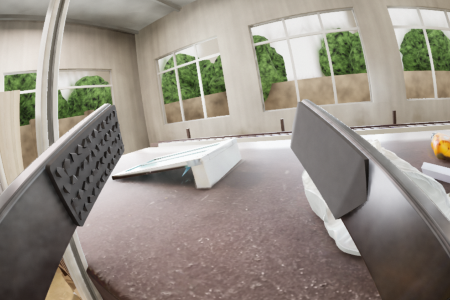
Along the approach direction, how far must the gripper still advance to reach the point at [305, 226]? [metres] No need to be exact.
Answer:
It's 0.12 metres.
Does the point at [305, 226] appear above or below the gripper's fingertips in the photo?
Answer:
The point at [305, 226] appears below the gripper's fingertips in the photo.
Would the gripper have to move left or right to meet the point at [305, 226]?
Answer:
I'm going with right.
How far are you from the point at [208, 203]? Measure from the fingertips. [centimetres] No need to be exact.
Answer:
The fingertips are 44 centimetres from the point at [208, 203].
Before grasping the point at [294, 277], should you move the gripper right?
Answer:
Yes
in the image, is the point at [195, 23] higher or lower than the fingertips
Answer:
The point at [195, 23] is higher in the image.
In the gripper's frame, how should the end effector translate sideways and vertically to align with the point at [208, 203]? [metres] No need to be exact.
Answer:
The sideways and vertical offset from the gripper's axis to the point at [208, 203] is 0.01 metres to the right and 0.34 metres down.
